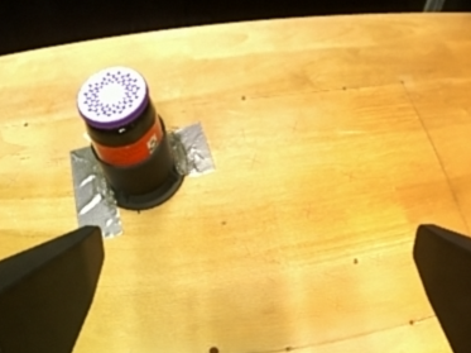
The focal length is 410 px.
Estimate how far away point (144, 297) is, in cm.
38.3
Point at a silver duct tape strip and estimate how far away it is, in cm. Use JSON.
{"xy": [187, 151], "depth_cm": 47.9}
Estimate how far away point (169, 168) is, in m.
0.443
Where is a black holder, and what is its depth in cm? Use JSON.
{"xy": [153, 185], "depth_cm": 43.1}
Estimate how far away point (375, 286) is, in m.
0.381
